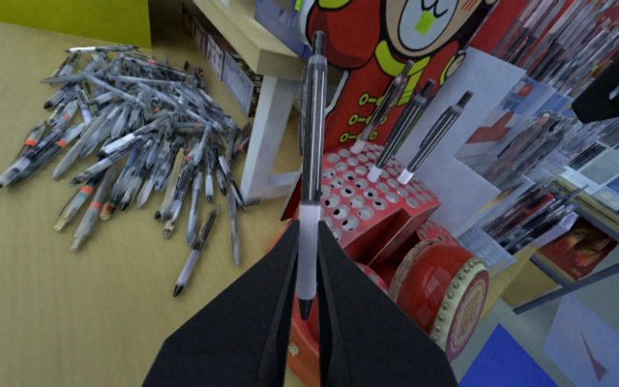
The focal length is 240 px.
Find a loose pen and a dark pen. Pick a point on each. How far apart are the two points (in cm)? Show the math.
Loose pen: at (89, 187), depth: about 31.0 cm
Dark pen: at (309, 225), depth: about 11.4 cm
Gap across the image: about 28.8 cm
Depth gap = 31.0 - 11.4 = 19.6 cm
Straight-line distance = sqrt(gap across the image^2 + depth gap^2) = sqrt(28.8^2 + 19.6^2) = 34.8 cm
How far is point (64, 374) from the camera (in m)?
0.20
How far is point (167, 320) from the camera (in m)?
0.25
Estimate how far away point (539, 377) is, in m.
1.25
